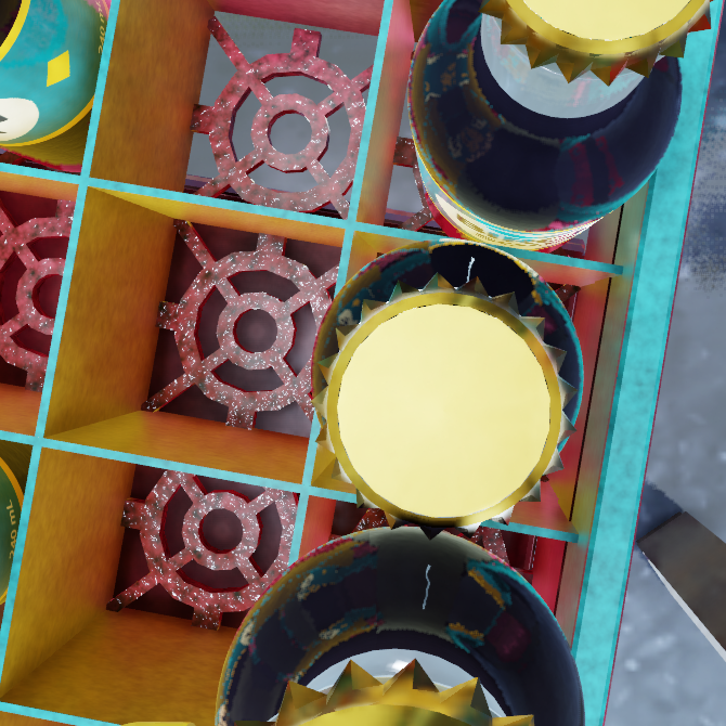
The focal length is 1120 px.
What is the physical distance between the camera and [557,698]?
146mm

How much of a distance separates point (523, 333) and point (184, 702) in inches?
7.58

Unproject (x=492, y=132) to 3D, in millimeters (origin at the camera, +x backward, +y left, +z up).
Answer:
(-189, -22, 39)

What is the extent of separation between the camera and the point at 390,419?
12.7cm

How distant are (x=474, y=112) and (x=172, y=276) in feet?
0.591

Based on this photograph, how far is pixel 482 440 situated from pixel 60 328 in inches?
6.38

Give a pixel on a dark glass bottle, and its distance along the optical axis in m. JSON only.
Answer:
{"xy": [514, 106], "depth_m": 0.171}

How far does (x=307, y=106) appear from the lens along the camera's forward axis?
0.339 m

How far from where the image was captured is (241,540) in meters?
0.352

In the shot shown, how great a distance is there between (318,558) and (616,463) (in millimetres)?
102

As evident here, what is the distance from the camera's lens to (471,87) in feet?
0.613

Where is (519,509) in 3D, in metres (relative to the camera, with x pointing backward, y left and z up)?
(-0.277, -0.038, -0.036)

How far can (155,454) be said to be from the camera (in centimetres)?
26.8

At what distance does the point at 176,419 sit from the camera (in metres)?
0.338

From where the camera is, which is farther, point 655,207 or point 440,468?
point 655,207

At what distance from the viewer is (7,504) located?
0.279 meters

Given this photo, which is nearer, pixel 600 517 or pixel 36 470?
pixel 600 517

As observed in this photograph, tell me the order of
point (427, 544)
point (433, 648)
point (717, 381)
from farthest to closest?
point (717, 381) > point (427, 544) > point (433, 648)
